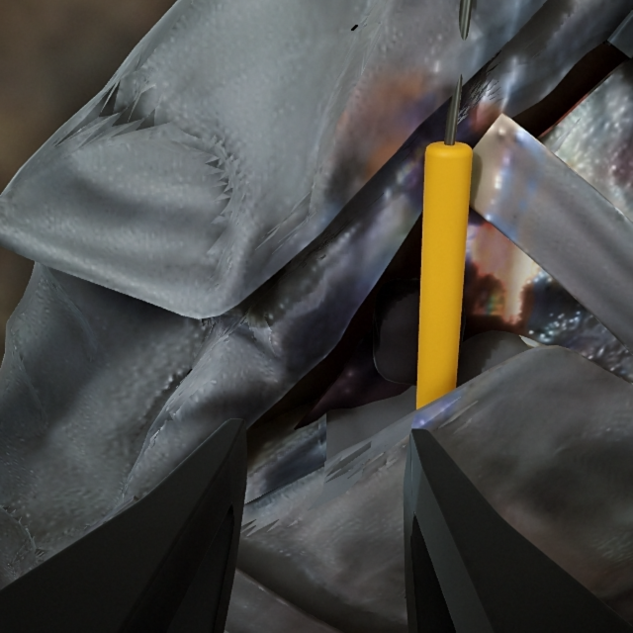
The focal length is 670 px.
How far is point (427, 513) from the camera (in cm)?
9.3
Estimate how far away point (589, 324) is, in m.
0.224
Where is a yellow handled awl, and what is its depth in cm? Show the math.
Position in the image: (442, 277)
Opposite edges: (422, 240), (465, 243)
Apparent size = √((465 − 422)² + (243 − 240)²) = 43 px
Physical size ≈ 1.1 cm
Depth = focal length × physical size / apparent size = 670 × 1.1 / 43 = 17.1 cm
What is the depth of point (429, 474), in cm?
9.4
